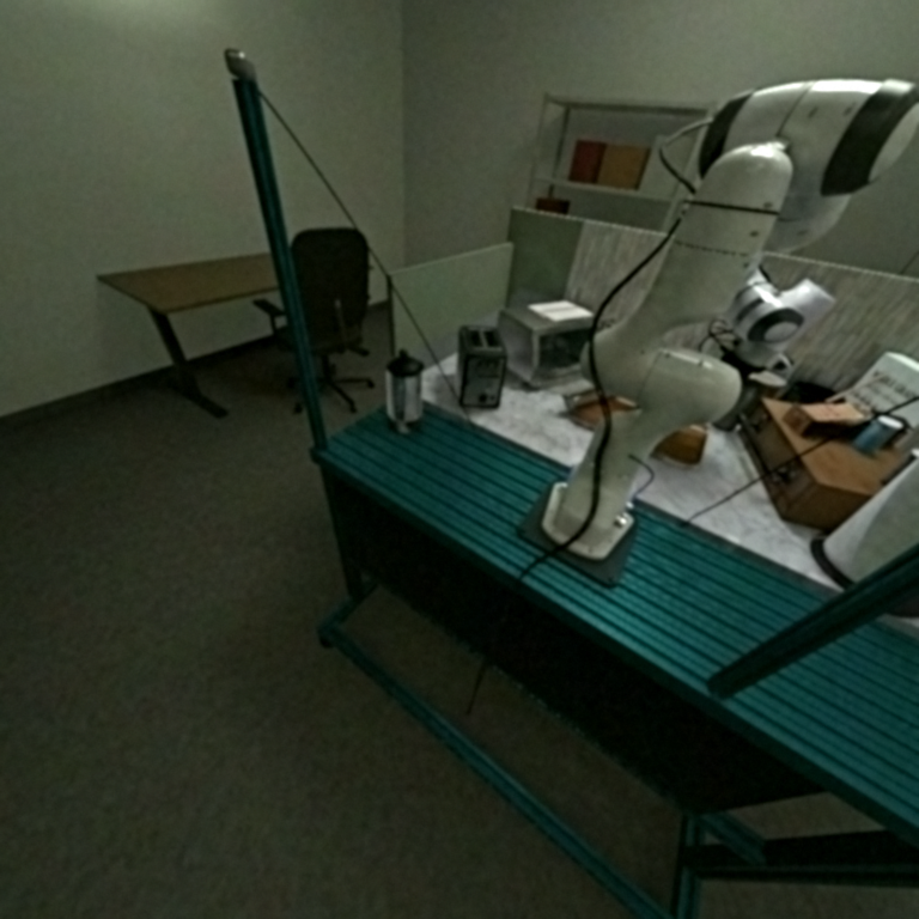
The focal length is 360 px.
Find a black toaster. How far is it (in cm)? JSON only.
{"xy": [484, 363], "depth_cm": 102.7}
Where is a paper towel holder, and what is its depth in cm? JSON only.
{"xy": [820, 537], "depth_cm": 82.3}
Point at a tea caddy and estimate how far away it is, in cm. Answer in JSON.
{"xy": [796, 417], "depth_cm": 94.5}
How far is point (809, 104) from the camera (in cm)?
41.8
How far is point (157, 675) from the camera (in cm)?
124.4
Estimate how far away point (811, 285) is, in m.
0.73
